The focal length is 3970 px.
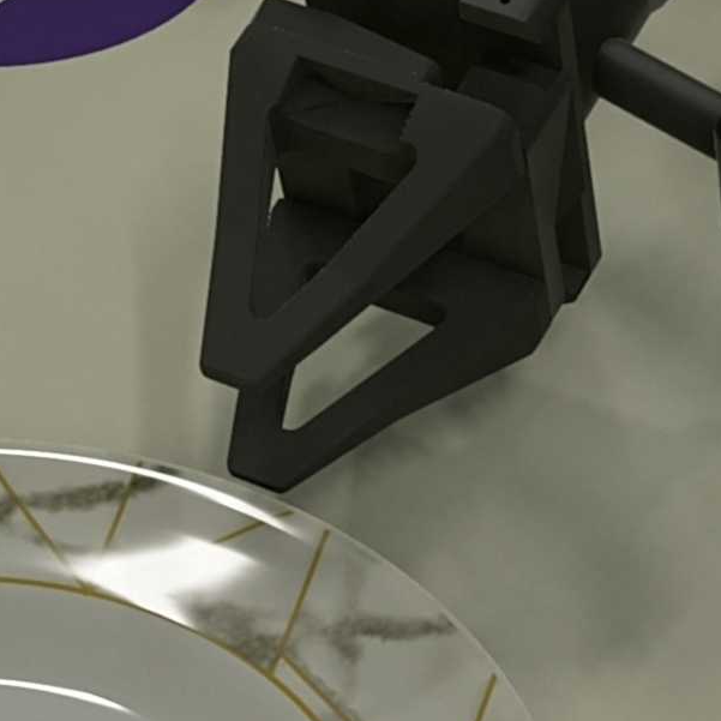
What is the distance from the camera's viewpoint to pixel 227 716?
0.821 meters

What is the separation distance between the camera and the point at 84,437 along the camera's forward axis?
3.000ft

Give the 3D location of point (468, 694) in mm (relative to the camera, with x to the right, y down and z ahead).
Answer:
(22, 68, 812)

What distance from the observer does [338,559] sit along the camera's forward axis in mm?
842

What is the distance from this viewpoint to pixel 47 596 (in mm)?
843

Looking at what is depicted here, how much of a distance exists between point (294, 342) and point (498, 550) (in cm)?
8.4

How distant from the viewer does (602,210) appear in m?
0.983

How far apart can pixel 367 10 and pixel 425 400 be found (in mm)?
87

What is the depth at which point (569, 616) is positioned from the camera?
870 millimetres

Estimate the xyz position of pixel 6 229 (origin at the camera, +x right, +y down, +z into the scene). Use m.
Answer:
(-0.087, -0.032, 0.975)

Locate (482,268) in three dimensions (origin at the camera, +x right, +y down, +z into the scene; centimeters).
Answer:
(2.7, -2.1, 89.2)

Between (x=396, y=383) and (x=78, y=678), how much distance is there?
0.328ft

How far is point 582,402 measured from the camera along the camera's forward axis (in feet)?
3.038

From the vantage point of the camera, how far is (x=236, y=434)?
0.870 meters

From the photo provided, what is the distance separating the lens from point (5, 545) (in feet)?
2.795

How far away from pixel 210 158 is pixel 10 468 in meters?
0.158

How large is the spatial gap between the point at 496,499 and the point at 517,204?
73 millimetres

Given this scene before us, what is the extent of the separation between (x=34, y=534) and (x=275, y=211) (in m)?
0.104
